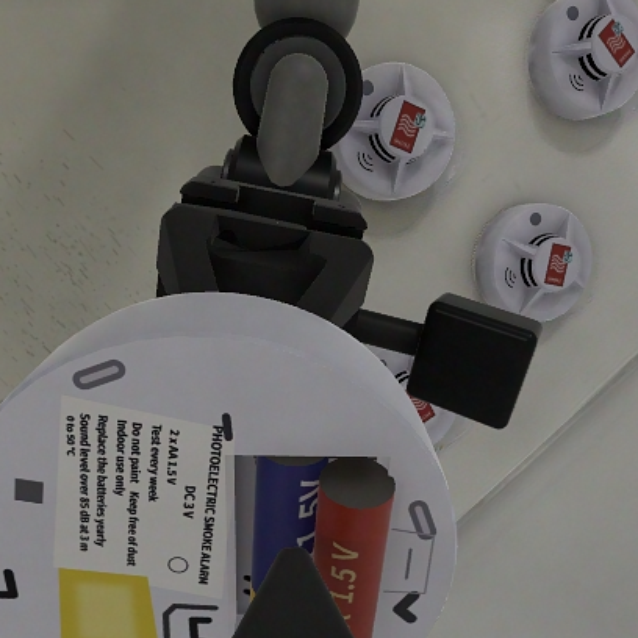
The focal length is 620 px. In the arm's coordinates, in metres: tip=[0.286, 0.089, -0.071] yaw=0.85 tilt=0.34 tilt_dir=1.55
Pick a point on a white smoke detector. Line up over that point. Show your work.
White smoke detector: at (535, 277)
Going straight down, the gripper lands at: (280, 550)
Gap right in the image: about 0.280 m
Gap up in the image: about 0.030 m
Image right, in the arm's axes = (cos(yaw), sin(yaw)) = (cos(0.85), sin(0.85)) = (0.660, 0.751)
Image up, in the arm's axes = (-sin(yaw), cos(yaw)) = (-0.751, 0.660)
Move = gap right * image right + gap up * image up = 0.280 * (0.660, 0.751) + 0.030 * (-0.751, 0.660) = (0.162, 0.230) m
Goal = tip + move = (0.286, 0.089) + (0.162, 0.230) = (0.448, 0.319) m
Length of the move = sqrt(0.162^2 + 0.230^2) = 0.281 m
Lined up already (within 0.02 m)? 0.281 >= 0.02, so no
